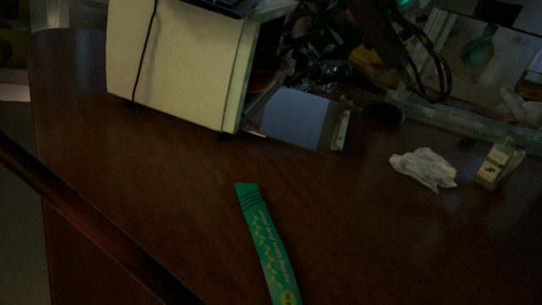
Seen from the camera, the crumpled white paper at pixel (426, 172) lies at a depth of 64 cm.
The direct distance between the green flat packet at pixel (283, 281) and the black computer mouse at pixel (385, 112) works out to 60 cm.
The distance between the lens and the small clear jar at pixel (493, 163) is 65 cm.
